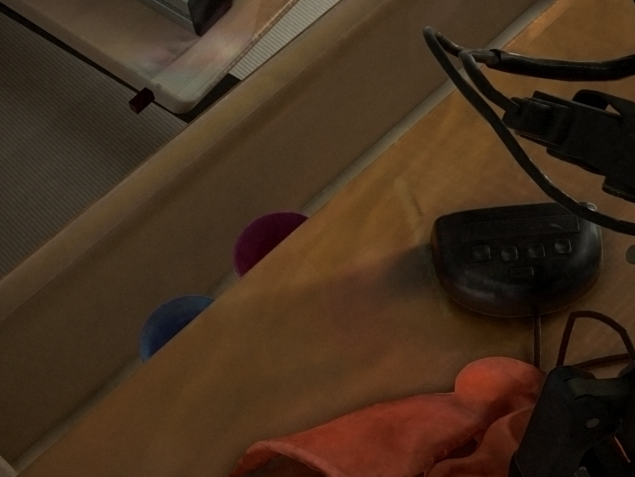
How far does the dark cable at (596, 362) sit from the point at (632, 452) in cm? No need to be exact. 19 cm
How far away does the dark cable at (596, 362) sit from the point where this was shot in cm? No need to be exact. 65 cm
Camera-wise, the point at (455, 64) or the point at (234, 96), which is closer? the point at (234, 96)
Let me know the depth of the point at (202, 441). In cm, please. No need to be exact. 66 cm
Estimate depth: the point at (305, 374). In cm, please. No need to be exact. 68 cm
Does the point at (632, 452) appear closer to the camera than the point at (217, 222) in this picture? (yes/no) yes
